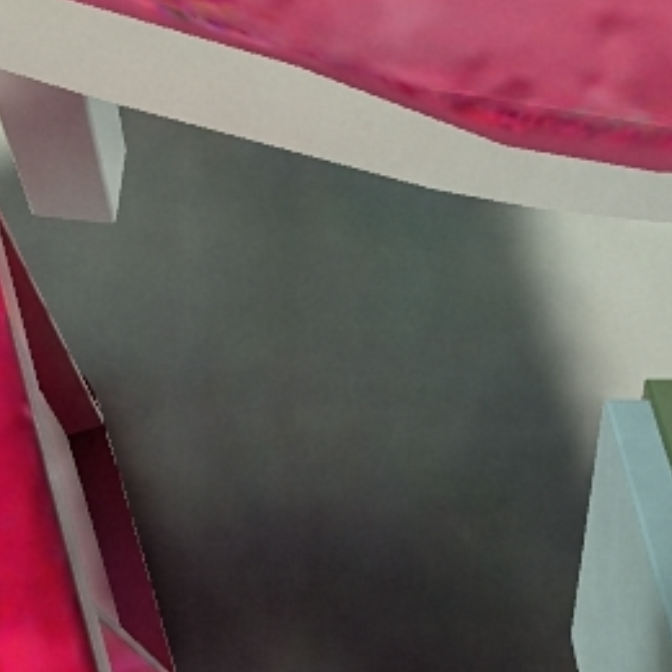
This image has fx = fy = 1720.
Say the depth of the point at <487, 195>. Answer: 11.3 in.
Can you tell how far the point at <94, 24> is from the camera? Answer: 10.3 in.
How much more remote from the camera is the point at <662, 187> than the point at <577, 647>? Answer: 5.7 in.
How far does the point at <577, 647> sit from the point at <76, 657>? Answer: 6.4 in.
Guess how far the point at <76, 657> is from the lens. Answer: 10.9 in.
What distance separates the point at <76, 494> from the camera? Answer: 21.0 in.
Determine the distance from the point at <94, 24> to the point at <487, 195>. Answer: 2.8 in.
